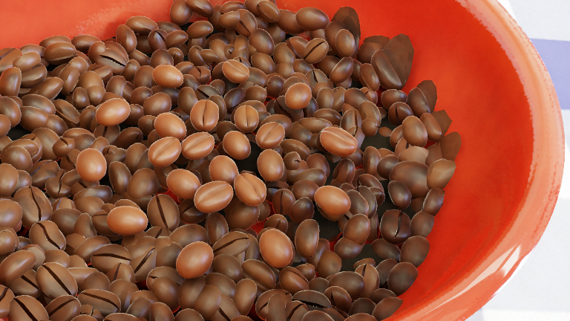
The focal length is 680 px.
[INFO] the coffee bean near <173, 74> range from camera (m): 0.198
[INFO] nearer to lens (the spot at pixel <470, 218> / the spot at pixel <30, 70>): spot at pixel <470, 218>
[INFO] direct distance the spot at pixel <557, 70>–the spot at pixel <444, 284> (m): 0.162
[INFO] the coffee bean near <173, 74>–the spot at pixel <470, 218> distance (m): 0.093
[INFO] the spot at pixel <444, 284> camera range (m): 0.124
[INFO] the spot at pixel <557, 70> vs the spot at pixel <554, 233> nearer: spot at pixel <554, 233>
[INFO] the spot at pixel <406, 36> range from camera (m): 0.203
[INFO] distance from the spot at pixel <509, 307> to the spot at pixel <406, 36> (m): 0.082
